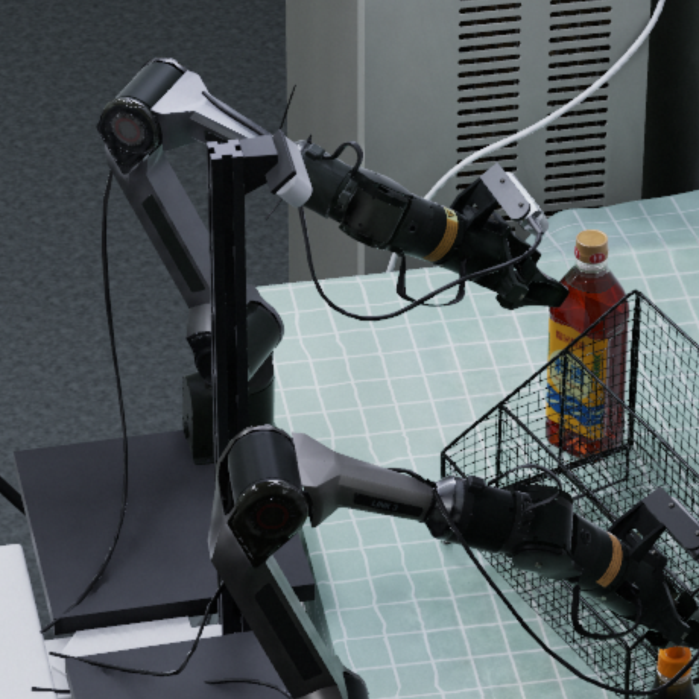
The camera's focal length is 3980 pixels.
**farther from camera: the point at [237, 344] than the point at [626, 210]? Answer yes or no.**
no

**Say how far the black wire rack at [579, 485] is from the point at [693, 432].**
They're about 1.2 ft apart.

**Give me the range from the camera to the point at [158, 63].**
Looks like 13.0 ft.

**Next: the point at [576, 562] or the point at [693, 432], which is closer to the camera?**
The point at [576, 562] is closest.

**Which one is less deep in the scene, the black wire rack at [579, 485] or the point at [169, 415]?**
The black wire rack at [579, 485] is nearer the lens.

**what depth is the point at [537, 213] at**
That's 12.8 ft.

